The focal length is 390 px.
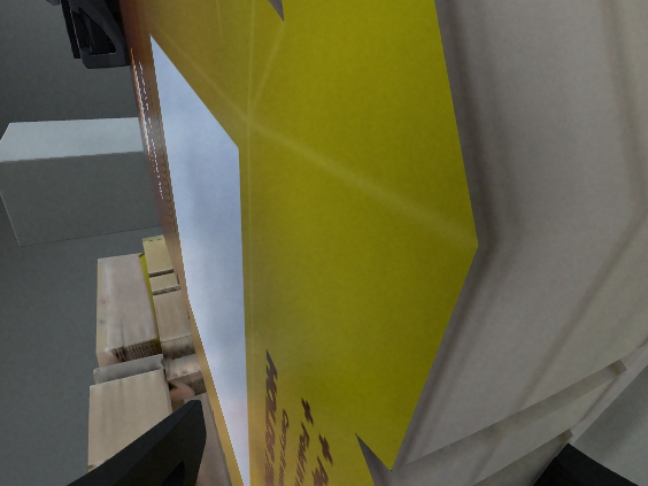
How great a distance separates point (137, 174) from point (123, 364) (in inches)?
47.65

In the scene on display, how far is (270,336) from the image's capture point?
0.227 ft

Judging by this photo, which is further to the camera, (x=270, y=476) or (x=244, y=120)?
(x=270, y=476)

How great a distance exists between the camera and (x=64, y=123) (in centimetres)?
145.5

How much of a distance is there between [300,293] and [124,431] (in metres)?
0.238

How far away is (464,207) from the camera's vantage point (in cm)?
2.3

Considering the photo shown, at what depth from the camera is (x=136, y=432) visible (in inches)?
9.13

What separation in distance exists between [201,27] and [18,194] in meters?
1.481

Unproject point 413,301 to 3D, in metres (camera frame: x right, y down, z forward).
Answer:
(0.007, 0.004, 0.029)

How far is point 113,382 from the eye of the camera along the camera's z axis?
0.849 ft

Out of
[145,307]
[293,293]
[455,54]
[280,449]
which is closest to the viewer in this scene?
[455,54]

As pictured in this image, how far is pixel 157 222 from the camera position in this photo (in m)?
1.458

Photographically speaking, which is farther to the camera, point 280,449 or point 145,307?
point 145,307

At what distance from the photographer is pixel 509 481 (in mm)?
65

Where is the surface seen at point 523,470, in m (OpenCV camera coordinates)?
(0.033, 0.038, 0.065)

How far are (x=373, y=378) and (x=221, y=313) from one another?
89 millimetres

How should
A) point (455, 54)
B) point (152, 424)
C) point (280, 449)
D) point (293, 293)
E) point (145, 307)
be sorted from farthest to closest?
point (145, 307)
point (152, 424)
point (280, 449)
point (293, 293)
point (455, 54)

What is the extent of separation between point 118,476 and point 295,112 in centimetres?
7.3

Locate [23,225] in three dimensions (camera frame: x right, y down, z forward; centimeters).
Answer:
(-97.2, -5.6, 127.2)

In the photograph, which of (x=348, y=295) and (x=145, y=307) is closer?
(x=348, y=295)

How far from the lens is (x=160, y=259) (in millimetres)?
376

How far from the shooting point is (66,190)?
1271 mm
